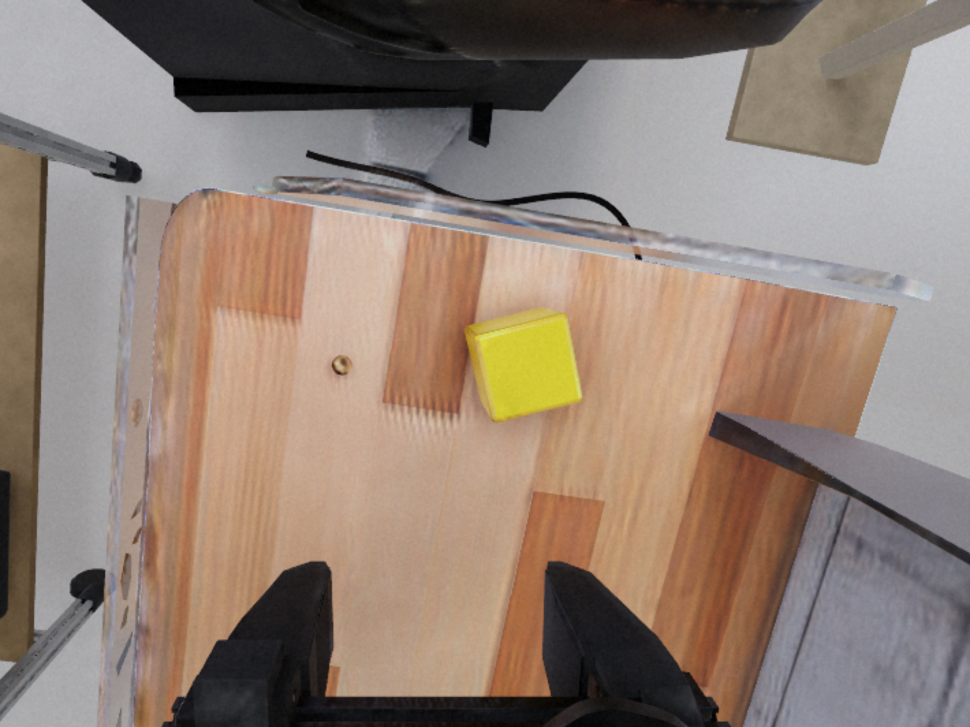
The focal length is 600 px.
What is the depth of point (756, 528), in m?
0.231
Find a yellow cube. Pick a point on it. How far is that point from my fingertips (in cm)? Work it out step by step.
Where the fingertips would meet: at (436, 602), depth ≈ 15.1 cm
Yellow cube: at (536, 375), depth ≈ 18.5 cm
Forward = object depth − fingertip depth = 18.5 − 15.1 = 3.4 cm
Right of the fingertips ≈ 3.2 cm
Down from the fingertips ≈ -5.8 cm
Distance = √(forward² + right² + down²) = √(3.4² + 3.2² + (-5.8)²) = 7.4 cm
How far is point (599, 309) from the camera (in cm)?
21.1
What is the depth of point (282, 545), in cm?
22.7
